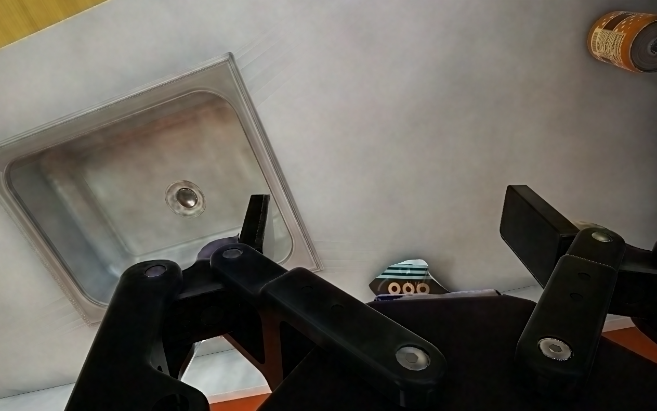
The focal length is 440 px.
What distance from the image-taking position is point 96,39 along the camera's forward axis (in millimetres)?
605

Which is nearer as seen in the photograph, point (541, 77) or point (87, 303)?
point (541, 77)

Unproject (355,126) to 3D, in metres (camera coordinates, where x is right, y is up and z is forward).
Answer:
(0.038, 0.111, 0.625)

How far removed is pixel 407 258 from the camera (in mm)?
714

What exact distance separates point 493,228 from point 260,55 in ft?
1.387

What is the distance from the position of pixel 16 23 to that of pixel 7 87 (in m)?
1.073

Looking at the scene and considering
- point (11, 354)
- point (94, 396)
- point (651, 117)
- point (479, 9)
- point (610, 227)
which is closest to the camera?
point (94, 396)

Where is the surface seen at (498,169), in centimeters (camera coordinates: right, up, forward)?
(24.3, 5.2, 63.3)

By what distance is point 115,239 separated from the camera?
34.74 inches

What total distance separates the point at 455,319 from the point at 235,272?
0.052 metres

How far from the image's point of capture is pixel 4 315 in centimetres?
85.7

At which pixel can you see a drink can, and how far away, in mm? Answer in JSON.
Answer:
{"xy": [614, 35], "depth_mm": 484}

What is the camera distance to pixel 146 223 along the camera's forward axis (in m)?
0.863

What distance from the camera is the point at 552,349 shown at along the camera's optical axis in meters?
0.077

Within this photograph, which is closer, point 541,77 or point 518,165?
point 541,77

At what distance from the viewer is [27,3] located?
1.428 m

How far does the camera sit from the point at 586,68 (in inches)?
22.15

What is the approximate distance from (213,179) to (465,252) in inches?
17.98
